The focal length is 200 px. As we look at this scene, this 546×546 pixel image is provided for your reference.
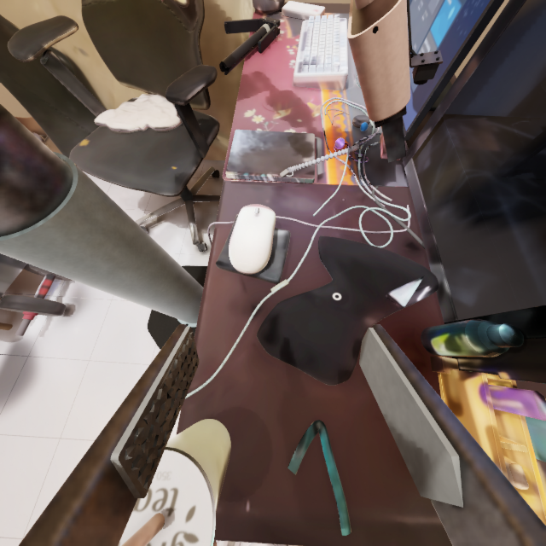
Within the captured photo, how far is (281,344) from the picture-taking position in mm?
274

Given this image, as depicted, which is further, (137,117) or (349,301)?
(137,117)

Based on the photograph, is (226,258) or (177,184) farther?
(177,184)

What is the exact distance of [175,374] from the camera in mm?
79

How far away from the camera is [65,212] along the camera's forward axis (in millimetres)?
291

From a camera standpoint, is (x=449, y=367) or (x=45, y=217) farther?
(x=45, y=217)

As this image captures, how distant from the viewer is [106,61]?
0.797 metres

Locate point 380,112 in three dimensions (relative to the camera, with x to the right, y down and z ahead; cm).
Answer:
(13.9, -20.7, 25.6)

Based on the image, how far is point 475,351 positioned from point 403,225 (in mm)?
223

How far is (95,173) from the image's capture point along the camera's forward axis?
30.92 inches

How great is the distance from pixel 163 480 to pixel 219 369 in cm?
13.2

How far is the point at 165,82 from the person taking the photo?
88.6 centimetres

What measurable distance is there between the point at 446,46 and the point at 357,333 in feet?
1.555

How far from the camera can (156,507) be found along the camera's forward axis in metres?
0.132

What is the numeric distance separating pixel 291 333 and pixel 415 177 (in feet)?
1.202

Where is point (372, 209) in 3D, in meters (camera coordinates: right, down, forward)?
(0.182, -0.116, 0.364)

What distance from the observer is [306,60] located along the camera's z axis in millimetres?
511
